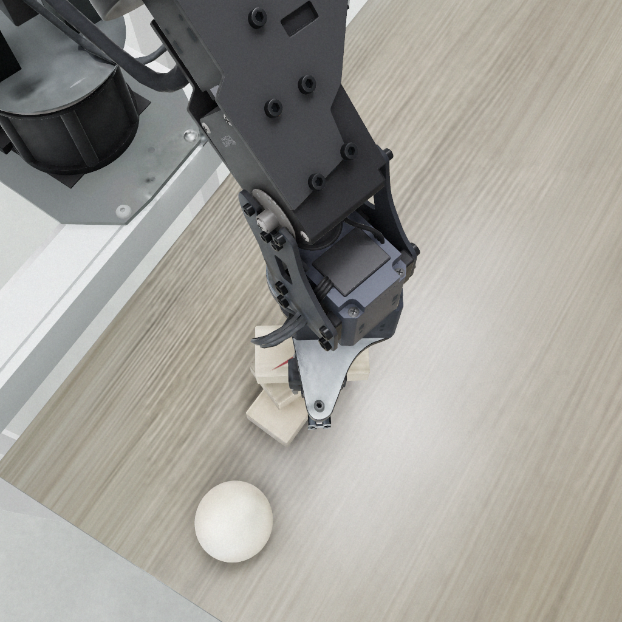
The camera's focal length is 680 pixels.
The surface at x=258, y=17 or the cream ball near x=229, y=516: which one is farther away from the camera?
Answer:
The cream ball near x=229, y=516 lies farther out.
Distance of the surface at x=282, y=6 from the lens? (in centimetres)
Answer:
The surface at x=282, y=6 sits about 18.4 cm away.
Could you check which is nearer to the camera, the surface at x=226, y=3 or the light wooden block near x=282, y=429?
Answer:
Pretty sure it's the surface at x=226, y=3.
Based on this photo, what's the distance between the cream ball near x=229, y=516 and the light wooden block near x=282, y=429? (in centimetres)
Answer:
It comes to 6.2 cm.
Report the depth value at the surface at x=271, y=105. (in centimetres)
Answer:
The camera is 18.3 cm from the surface at x=271, y=105.
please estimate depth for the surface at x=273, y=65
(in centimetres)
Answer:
Close to 18.5 cm.
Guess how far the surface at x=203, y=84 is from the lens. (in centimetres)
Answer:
I'd estimate 20.1 cm.
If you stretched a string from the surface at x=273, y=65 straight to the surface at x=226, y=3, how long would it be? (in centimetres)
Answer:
Somewhere around 2.0 cm.
